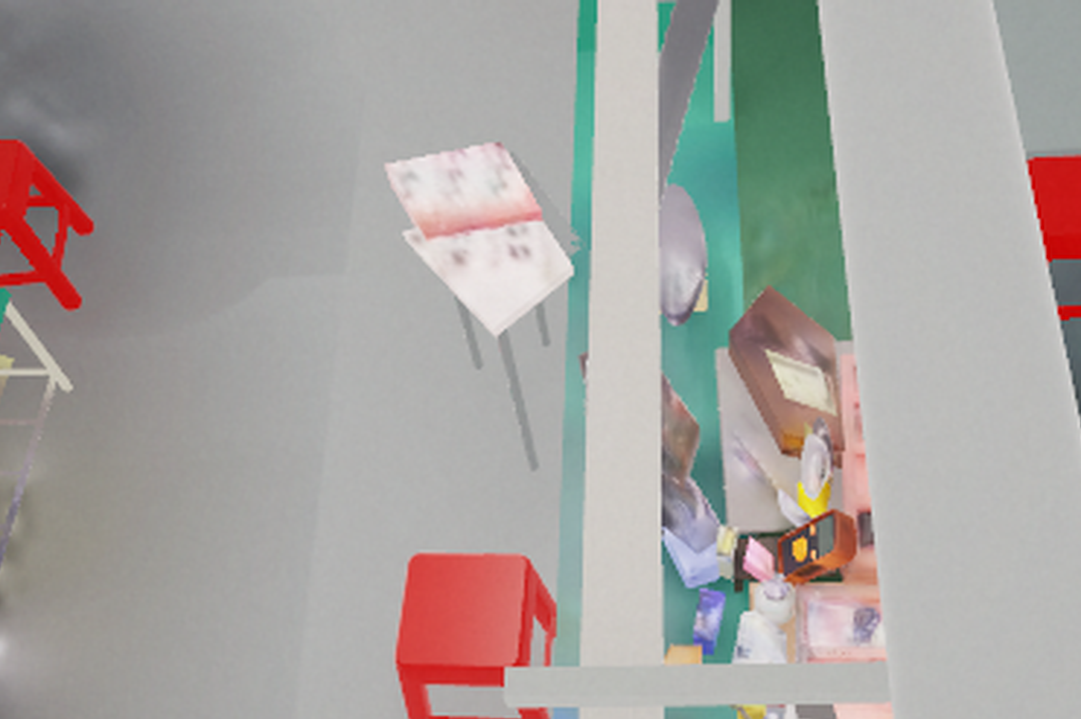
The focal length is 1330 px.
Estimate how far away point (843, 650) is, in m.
2.381
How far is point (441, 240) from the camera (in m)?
3.055
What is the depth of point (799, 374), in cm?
262.3
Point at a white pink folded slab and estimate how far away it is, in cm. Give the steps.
Pixel: (517, 272)
Edges: (449, 288), (520, 224)
Span in pixels = √((520 - 449)² + (288 - 224)²) = 96 px
True span ≈ 23.0 cm
Depth = focal length · true span / span in pixels = 1330 · 23.0 / 96 = 318.6 cm
